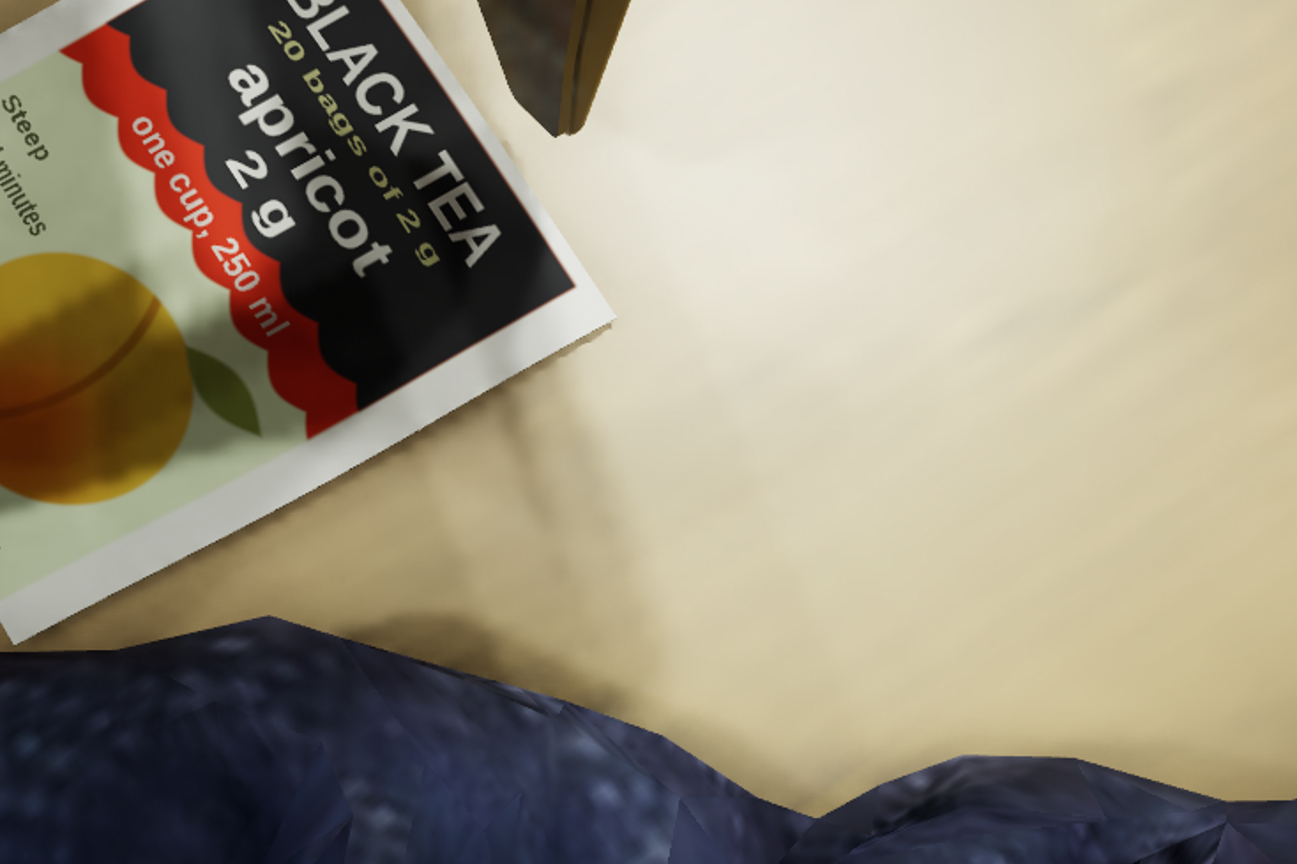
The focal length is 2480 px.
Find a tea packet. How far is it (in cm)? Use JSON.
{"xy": [136, 361], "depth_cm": 24.1}
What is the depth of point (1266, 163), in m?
0.25
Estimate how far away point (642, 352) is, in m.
0.25
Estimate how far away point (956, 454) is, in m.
0.24
